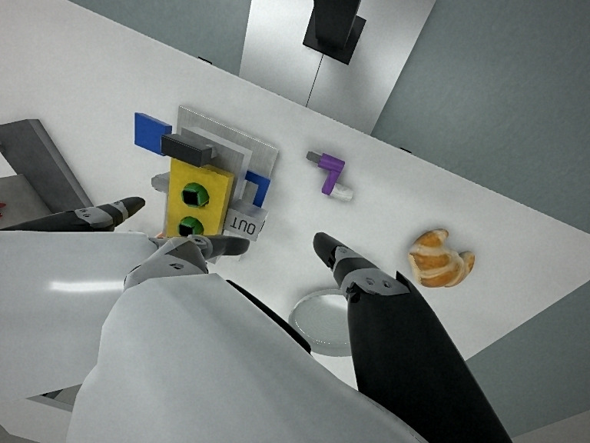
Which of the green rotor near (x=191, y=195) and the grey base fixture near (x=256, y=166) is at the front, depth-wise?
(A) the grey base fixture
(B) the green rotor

B

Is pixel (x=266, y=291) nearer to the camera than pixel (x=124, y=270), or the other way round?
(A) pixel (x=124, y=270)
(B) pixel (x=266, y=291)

A

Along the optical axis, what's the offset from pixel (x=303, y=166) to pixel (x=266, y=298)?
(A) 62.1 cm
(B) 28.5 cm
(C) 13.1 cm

C

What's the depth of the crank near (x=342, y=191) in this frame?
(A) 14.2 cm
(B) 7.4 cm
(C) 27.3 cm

C

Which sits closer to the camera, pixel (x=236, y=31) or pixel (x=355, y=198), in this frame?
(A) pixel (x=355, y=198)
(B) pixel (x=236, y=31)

A

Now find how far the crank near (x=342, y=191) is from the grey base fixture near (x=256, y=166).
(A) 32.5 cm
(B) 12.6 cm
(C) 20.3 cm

B

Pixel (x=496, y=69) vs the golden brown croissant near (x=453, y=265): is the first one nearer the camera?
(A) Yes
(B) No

B

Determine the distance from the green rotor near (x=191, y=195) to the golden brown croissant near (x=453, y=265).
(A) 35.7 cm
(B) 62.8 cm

A

